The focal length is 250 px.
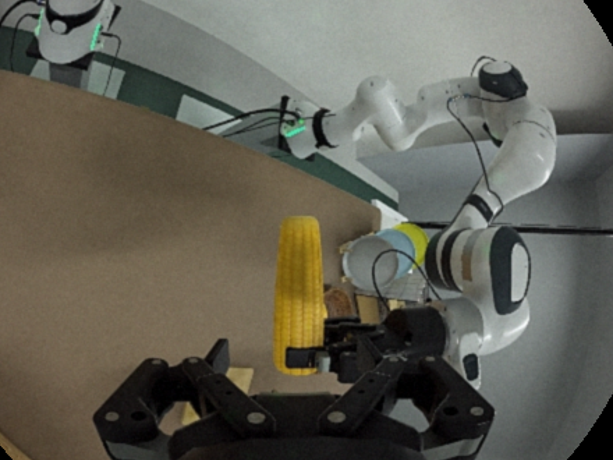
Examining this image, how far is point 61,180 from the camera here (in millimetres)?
243

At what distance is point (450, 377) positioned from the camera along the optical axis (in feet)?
0.280

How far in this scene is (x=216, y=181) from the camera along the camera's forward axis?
1.539 feet

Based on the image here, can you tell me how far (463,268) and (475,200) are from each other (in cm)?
15.5

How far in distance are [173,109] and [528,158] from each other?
4.509 ft

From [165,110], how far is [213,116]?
0.288m

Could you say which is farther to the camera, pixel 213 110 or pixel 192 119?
pixel 213 110

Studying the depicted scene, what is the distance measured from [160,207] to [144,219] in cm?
3.8

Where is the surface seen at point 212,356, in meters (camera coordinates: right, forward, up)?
(-0.050, 0.119, -0.069)

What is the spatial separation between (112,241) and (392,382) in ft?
1.342

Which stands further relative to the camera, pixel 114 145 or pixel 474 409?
pixel 114 145

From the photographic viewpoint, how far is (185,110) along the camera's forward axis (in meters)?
1.094

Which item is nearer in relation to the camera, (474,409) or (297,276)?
(474,409)

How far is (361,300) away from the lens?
0.924 metres

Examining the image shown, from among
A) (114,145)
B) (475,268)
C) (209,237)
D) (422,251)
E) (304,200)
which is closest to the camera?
(475,268)

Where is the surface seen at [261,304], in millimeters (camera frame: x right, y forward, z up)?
(-103, 560, -173)

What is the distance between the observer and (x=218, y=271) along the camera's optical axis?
1.551ft

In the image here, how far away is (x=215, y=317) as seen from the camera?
1.522ft

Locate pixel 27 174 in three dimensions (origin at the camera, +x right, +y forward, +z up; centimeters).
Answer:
(-40.1, 19.4, 7.5)

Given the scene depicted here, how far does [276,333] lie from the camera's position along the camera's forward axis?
22.8 cm

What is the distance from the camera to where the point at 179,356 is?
395mm

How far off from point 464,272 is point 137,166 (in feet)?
1.699

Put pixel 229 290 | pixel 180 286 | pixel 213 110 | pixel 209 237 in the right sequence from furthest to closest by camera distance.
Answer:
1. pixel 213 110
2. pixel 229 290
3. pixel 209 237
4. pixel 180 286
